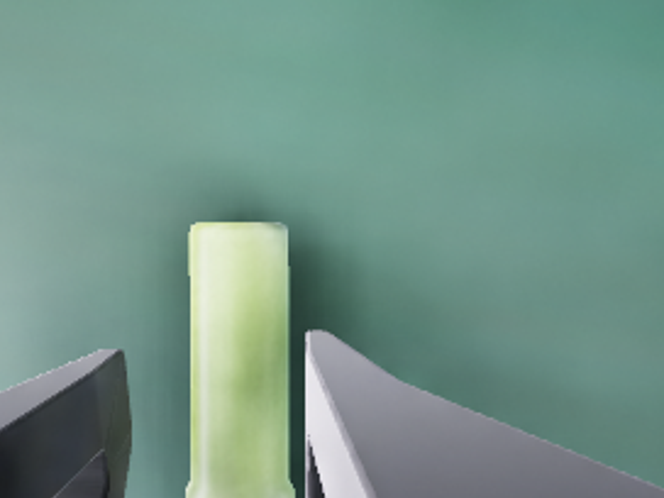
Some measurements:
### How far apart are pixel 535,3 and pixel 613,303 in real space, point to point? No need to be exact.
About 5 cm

### How far apart are pixel 106,313 and pixel 535,96 in real space, point to point? No need to be exact.
About 7 cm

### How far apart are pixel 18,213 and pixel 474,396 in real space, point to point? No need to be exact.
About 7 cm

### Give me the depth of pixel 535,96. No need to be exact.
About 14 cm

### What's the range from the camera to pixel 613,303? No need to be exact.
About 14 cm

### Guess how far pixel 18,213 is from the lens. No need to be exact.
About 13 cm

### Find the depth of pixel 535,3. No need to be exact.
About 14 cm

### How much distance separates the camera from pixel 445,228? No need to be exact.
About 14 cm

